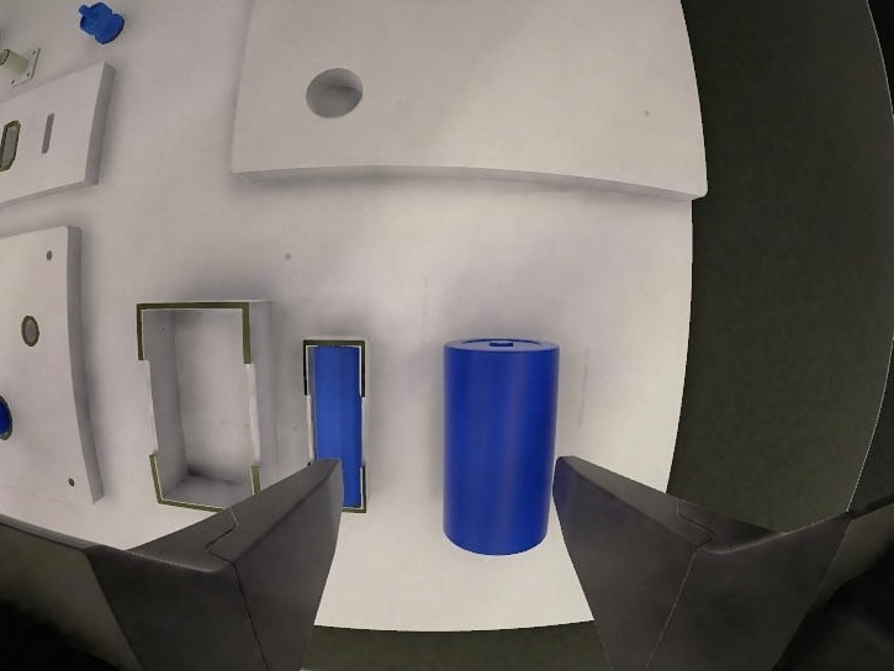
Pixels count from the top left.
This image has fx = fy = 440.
**Question:** Is the gripper pointing at the large blue cylinder located at (503, 380) tightly enough, meaning within 1 cm? (Y/N)
**Answer:** N

**Question:** In the wrist view, how should the gripper be shifted to sit in line with the small blue stepped cylinder located at (110, 24), in cm?
**Answer:** 13.0 cm to the left and 15.4 cm up

**Question:** How far do the arm's fingertips sit from the thin blue cylinder located at (344, 366), in cm?
**Answer:** about 4.6 cm

**Question:** Does the surface at (35, 385) lie on the left-hand or right-hand side of the gripper?
**Answer:** left

**Question:** How far are the pincers' tips from the surface at (199, 516), in cm?
**Answer:** about 10.7 cm

**Question:** Would the gripper still be short of the small blue stepped cylinder located at (110, 24) after advancing 3.4 cm in the direction it points? (Y/N)
**Answer:** Y

**Question:** Lateral shift needed to align the end effector with the surface at (850, 408), in cm?
**Answer:** 21.2 cm to the right

